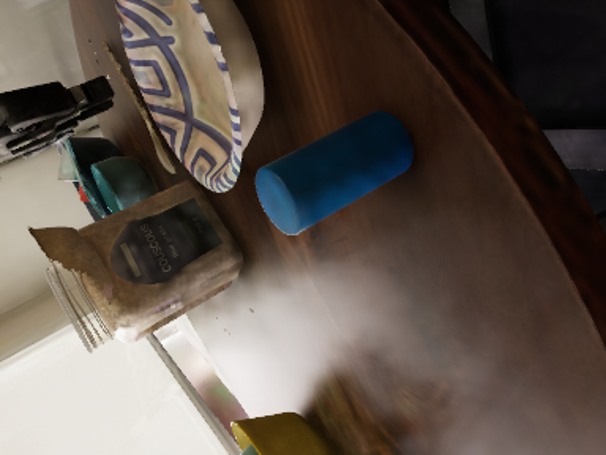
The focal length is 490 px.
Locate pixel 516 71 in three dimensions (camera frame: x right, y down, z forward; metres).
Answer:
(0.261, -0.191, 0.625)

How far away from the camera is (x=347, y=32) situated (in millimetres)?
203

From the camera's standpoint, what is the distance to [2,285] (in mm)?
1931

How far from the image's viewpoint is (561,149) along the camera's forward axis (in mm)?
617

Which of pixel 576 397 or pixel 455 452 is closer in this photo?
pixel 576 397

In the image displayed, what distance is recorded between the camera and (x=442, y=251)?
220 mm

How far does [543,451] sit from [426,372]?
0.07 m

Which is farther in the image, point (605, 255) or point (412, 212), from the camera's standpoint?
point (412, 212)

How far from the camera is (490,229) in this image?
0.19 metres

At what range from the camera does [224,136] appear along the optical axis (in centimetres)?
33.0

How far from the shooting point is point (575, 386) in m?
0.20

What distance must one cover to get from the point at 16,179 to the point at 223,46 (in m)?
1.94

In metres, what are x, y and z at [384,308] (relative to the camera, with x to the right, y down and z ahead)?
(0.046, 0.046, 0.285)

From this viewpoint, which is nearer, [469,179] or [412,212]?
[469,179]

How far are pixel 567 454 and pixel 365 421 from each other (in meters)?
0.19

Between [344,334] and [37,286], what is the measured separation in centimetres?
204.6

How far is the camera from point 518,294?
7.73 inches
